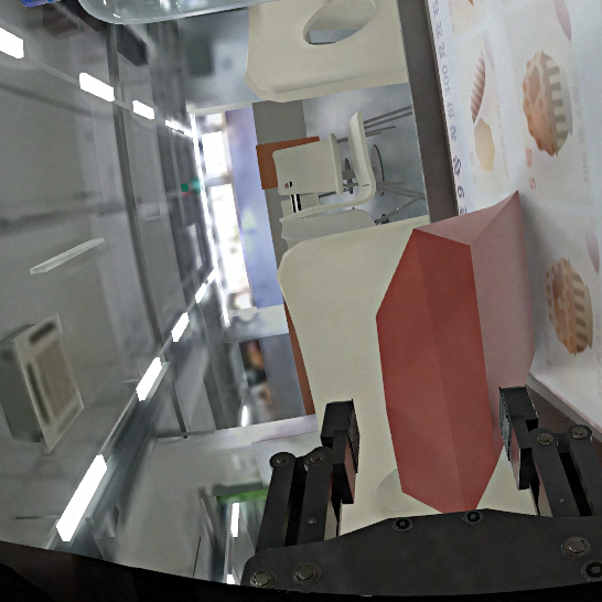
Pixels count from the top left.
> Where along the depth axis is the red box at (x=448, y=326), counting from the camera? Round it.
The red box at (x=448, y=326) sits about 16 cm away.
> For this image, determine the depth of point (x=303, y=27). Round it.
Looks like 44 cm.
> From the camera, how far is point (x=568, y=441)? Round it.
Maybe 14 cm.
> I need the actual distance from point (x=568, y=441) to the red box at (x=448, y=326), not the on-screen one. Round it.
Estimated: 5 cm.
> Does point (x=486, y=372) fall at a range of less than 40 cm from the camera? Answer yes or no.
Yes.
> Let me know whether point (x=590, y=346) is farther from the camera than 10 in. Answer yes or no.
No.
